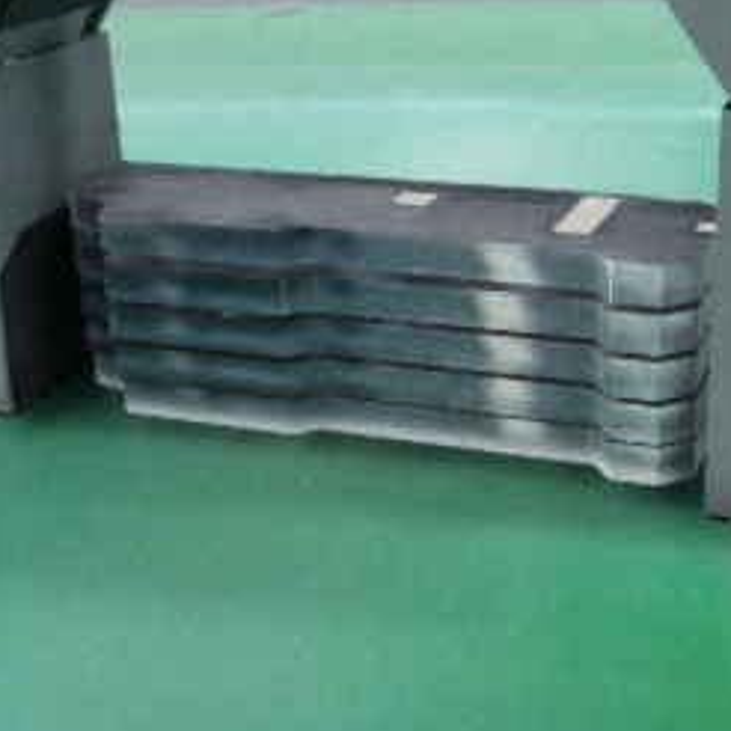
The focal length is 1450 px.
Does the camera see the spot at pixel (699, 361) at a greater distance than the spot at pixel (84, 87)? (Y/N)

N.

What's the distance to the spot at pixel (96, 301) from the camera position? Write numbers in words.

One hundred fifty-six millimetres.

From where the camera stands, is the spot at pixel (72, 298) or the spot at pixel (723, 503) closer?

The spot at pixel (723, 503).

depth of the spot at pixel (153, 390)
Write numbers in words.

One hundred fifty-two millimetres.

So how far away from us is the spot at pixel (358, 426) in this picture? Write numbers in words.

One hundred forty-six millimetres.

